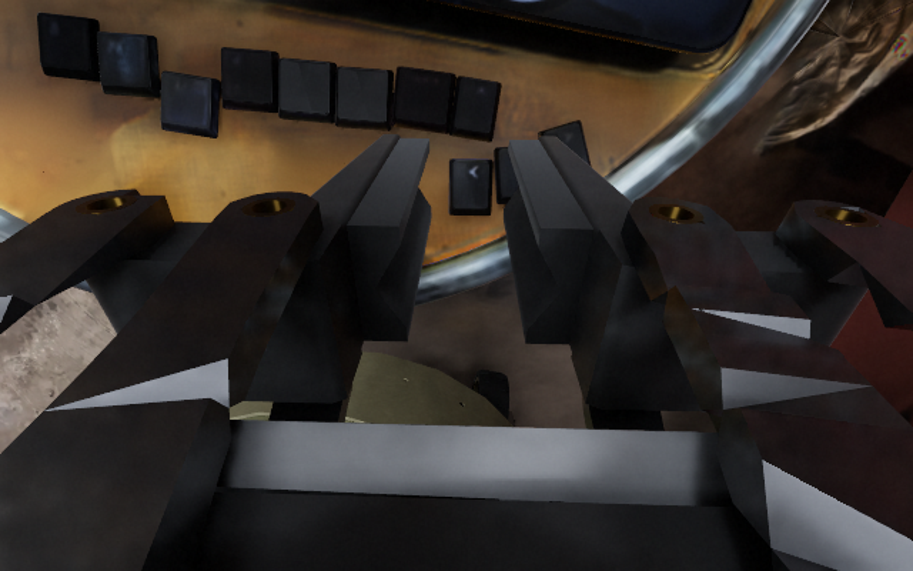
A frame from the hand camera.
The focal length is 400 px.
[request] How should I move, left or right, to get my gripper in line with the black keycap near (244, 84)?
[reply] left
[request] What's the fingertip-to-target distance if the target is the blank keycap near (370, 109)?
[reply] 44 millimetres
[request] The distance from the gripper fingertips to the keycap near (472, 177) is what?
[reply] 22 millimetres
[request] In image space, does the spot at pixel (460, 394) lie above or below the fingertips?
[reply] below
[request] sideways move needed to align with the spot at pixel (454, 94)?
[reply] left 5 millimetres
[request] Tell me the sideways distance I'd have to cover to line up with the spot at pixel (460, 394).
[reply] left 5 millimetres
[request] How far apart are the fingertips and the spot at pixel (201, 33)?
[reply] 97 millimetres
